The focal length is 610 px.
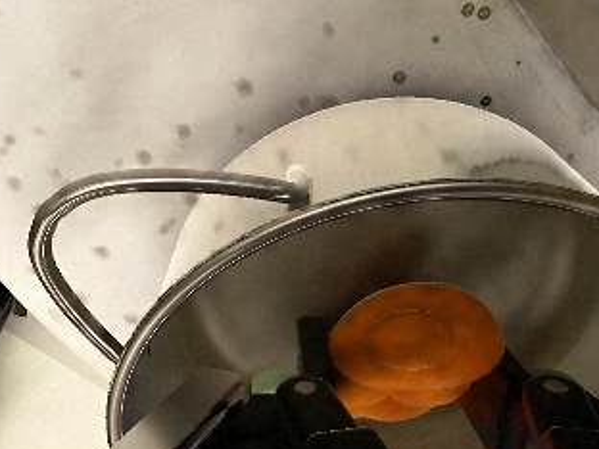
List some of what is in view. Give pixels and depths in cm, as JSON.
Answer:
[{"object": "orange bread", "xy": [390, 346], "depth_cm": 12.1}]

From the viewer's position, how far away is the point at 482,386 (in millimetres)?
145

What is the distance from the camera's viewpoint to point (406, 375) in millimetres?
131

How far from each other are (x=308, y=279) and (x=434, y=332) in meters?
0.07

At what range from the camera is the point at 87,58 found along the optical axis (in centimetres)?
14.6

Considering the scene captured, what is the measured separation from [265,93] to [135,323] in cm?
8.6

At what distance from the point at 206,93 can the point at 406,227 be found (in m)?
0.07

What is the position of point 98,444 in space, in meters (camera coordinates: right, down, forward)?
(-0.365, 0.401, 1.080)

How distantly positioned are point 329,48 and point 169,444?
96mm

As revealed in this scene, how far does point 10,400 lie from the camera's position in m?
1.01

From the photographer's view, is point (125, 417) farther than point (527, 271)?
No

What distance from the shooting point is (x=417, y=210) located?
170mm

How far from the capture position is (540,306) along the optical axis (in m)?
0.19

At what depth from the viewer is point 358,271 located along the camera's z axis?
18.0 cm

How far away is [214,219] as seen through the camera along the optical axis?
0.13m

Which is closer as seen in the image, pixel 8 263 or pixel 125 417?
pixel 125 417

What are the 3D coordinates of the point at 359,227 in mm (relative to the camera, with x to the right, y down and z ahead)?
(17, 1, 172)
